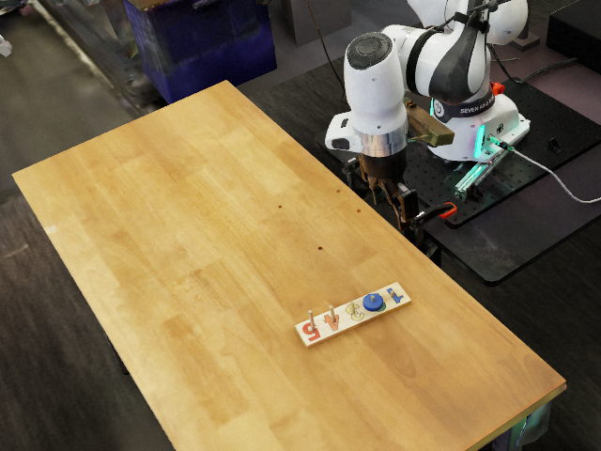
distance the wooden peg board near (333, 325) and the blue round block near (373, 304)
Approximately 0.08 metres.
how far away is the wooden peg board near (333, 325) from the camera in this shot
About 1.43 metres.
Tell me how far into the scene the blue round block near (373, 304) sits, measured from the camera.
It's roughly 1.44 metres from the lens.
